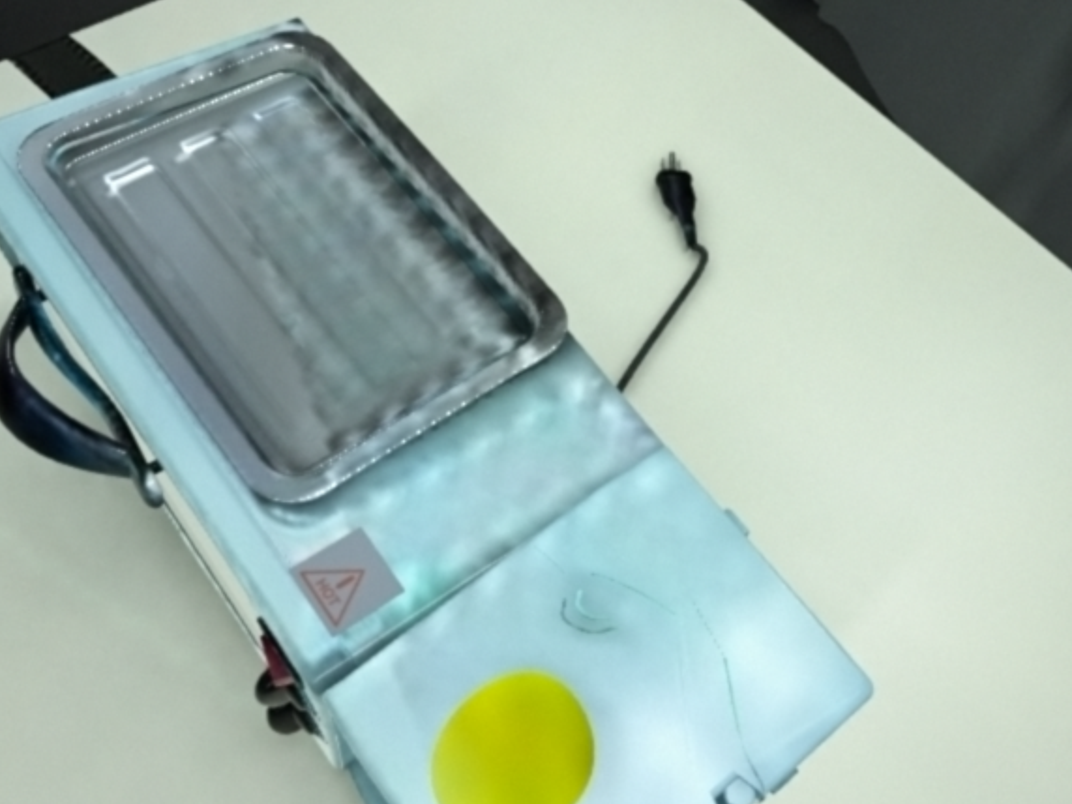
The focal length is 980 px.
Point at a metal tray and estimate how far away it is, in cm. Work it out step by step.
Pixel: (343, 293)
Endpoints: (146, 348), (424, 146)
Apparent size = sqrt((424 - 146)^2 + (348 - 146)^2) = 344 px
Physical size: about 16.2 cm
Depth = focal length * physical size / apparent size = 980 * 16.2 / 344 = 46.2 cm
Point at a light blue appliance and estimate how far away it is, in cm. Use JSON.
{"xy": [600, 613], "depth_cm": 39.4}
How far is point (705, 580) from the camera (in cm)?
40.9
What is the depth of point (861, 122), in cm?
87.7
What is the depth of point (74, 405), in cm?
61.4
